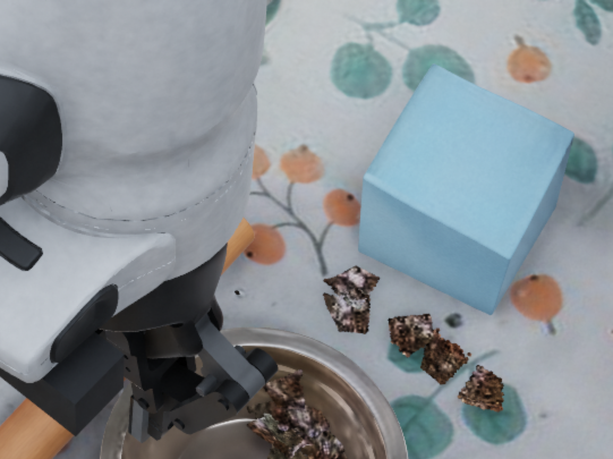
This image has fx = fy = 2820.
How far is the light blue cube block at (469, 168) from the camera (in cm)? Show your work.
Physical size: about 9.6 cm
Edges: (416, 279), (504, 98)
Size in pixels = sqrt((504 - 416)^2 + (279 - 98)^2) = 201 px
Depth = focal length * physical size / size in pixels = 2820 * 9.6 / 201 = 134.7 cm
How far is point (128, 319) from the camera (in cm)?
100.1
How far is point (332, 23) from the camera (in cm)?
139.4
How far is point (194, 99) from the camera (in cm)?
87.2
